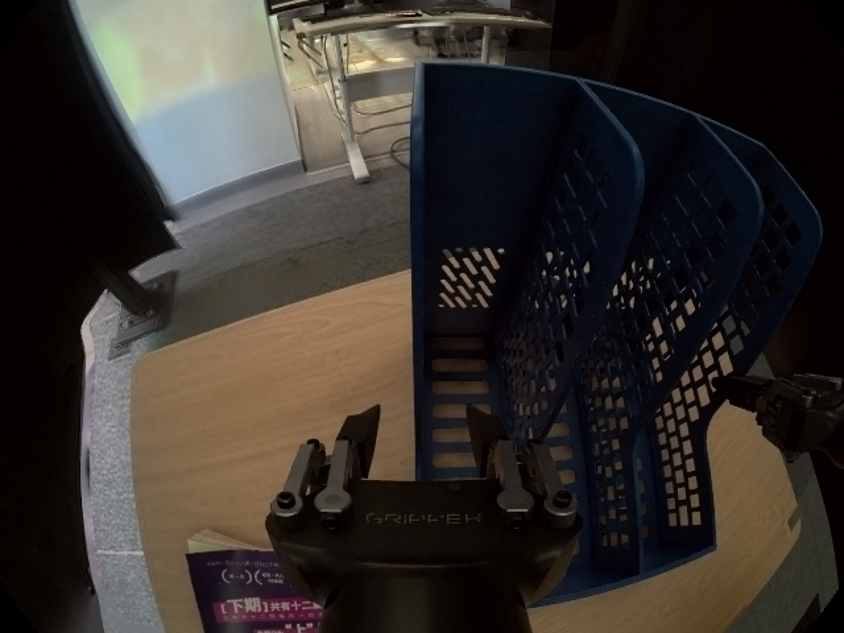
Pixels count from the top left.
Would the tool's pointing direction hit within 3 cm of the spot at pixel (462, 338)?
No.
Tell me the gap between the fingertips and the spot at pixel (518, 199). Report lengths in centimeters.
14.3 cm, roughly.
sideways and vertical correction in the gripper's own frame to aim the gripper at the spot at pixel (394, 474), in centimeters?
The gripper should go 2.6 cm to the left and 10.6 cm down.
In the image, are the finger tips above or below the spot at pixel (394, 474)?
The finger tips appear above the spot at pixel (394, 474) in the image.
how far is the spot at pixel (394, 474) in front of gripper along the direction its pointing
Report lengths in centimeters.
About 8.0 cm along the axis.
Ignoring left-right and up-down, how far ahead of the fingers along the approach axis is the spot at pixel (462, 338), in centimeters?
Roughly 16.7 cm ahead of the tips.
